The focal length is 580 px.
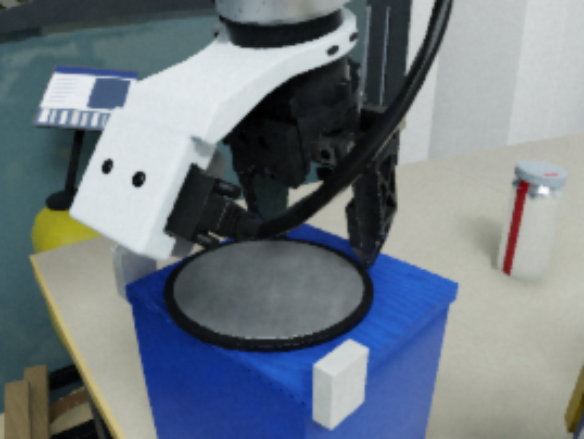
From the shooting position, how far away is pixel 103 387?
1.289ft

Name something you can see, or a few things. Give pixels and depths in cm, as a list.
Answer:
- crate [244, 422]: 25.0 cm
- round disc [328, 283]: 28.2 cm

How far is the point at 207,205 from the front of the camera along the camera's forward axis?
0.602ft

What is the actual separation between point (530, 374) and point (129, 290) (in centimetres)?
30.4

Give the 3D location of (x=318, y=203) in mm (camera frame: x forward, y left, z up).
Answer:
(158, -7, 4)

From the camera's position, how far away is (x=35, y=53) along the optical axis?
90.8 cm

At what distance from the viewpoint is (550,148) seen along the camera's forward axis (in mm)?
978

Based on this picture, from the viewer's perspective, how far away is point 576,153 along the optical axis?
966mm

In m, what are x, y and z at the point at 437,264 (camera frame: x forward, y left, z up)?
(0.566, -0.146, -0.044)

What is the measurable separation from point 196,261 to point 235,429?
0.091 m

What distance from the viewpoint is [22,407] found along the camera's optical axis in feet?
3.014

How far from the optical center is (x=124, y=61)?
1.011m

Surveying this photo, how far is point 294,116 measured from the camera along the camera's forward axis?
0.766 ft
